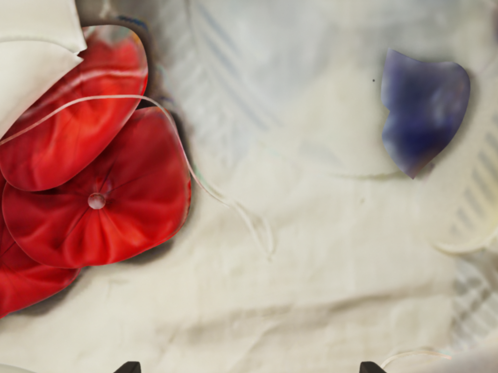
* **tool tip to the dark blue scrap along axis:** 8.9 centimetres
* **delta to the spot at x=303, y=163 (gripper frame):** 2.1 centimetres to the right, 2.3 centimetres up, 9.1 centimetres forward
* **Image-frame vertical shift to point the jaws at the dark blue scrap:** Up
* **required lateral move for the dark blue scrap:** Right
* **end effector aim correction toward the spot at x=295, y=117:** 1.8 centimetres to the right, 4.0 centimetres up
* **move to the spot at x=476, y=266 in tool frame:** 9.2 centimetres to the right, 1.9 centimetres down, 8.1 centimetres forward
